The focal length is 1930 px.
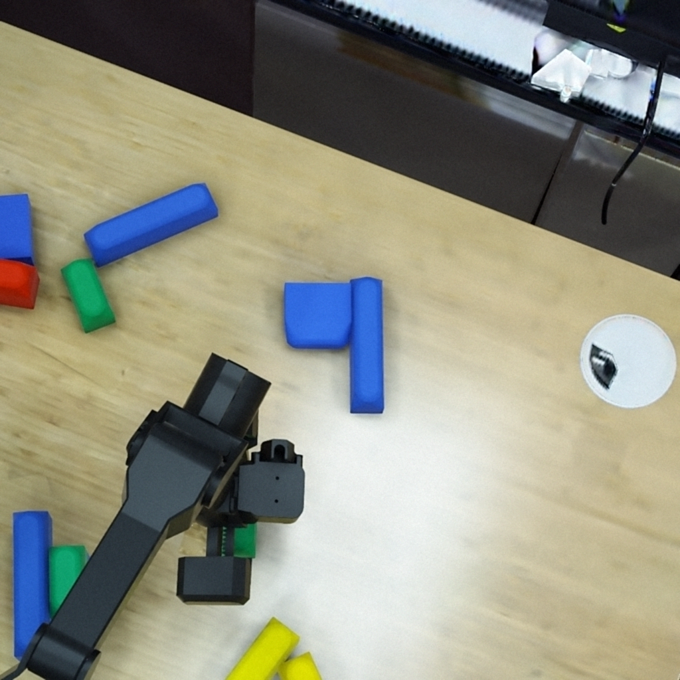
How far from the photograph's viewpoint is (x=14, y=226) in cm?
185.1

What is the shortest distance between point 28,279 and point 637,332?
1.931 ft

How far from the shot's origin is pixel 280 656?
173.2 centimetres

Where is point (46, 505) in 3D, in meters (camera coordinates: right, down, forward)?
(-0.275, 0.155, 1.813)

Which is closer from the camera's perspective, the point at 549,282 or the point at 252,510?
the point at 252,510

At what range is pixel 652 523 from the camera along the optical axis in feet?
6.03

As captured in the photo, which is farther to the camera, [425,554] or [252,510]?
[425,554]

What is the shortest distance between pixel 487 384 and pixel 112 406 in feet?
1.18

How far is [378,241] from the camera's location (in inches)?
74.78

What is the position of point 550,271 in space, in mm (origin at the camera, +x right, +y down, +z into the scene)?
(207, -67, 1900)

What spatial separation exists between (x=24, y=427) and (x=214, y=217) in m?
0.28

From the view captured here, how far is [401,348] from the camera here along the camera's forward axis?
1.87m

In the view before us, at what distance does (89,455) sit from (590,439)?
0.48 metres

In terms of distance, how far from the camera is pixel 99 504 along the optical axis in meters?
1.82

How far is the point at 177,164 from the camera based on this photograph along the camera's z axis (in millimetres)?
1910

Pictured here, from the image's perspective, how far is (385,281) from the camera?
1.89 meters
